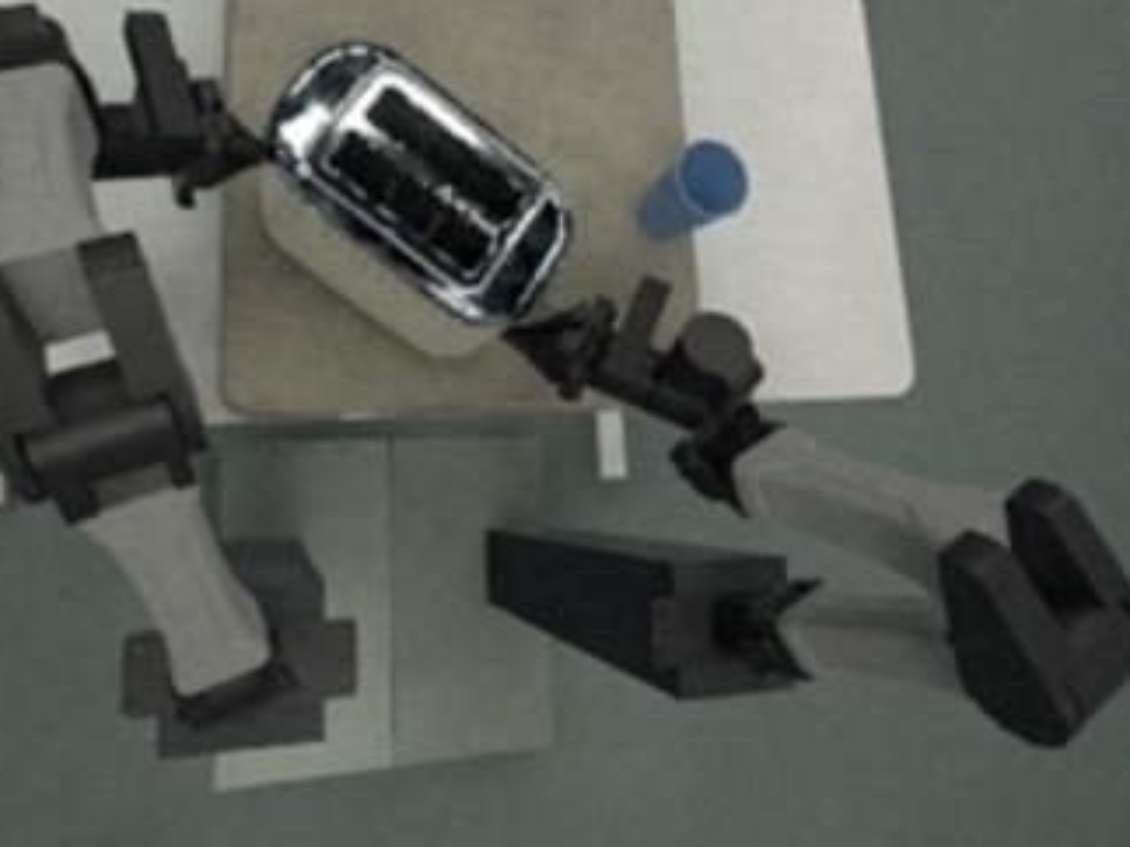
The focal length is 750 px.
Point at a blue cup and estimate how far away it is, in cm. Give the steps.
Position in the image: (697, 194)
Edge pixels: (654, 237), (737, 154)
Apparent span = √((737 − 654)² + (237 − 154)²) = 117 px
Actual span ≈ 11.7 cm
Depth = focal length × actual span ÷ apparent span = 750 × 11.7 ÷ 117 = 75.0 cm
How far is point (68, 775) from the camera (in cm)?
129.3
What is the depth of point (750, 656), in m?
0.696
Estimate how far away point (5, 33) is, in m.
0.524
